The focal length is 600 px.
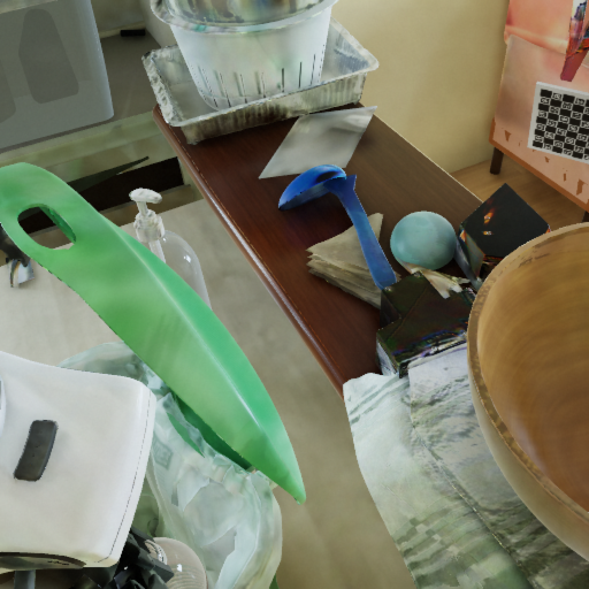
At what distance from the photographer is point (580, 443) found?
1.553ft

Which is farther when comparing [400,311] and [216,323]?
[400,311]

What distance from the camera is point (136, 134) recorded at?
4.101ft

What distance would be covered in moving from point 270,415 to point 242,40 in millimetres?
603

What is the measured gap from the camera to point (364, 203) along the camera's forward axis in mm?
725

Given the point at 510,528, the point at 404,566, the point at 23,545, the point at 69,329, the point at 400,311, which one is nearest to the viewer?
the point at 23,545

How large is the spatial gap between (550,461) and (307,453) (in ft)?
0.946

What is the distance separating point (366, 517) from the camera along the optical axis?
619 mm

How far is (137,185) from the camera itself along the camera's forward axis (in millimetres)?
1899

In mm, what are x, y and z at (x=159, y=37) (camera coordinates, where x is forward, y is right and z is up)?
(1506, -337, 642)

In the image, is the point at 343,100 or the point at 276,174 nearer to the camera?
the point at 276,174

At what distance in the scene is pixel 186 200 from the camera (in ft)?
4.707

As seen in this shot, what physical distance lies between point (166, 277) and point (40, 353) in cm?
58.3

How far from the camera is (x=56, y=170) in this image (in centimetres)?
126.2

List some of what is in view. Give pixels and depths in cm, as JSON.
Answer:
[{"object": "foil tray", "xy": [184, 105], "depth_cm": 91.6}, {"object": "blue utensil", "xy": [341, 184], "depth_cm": 71.2}, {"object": "black box", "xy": [414, 341], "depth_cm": 51.7}, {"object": "green lid", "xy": [234, 404], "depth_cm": 24.0}]

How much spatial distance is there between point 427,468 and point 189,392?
280 mm

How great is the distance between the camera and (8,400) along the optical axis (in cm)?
21.6

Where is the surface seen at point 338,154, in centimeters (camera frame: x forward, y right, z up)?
(79.7, 5.8, 18.5)
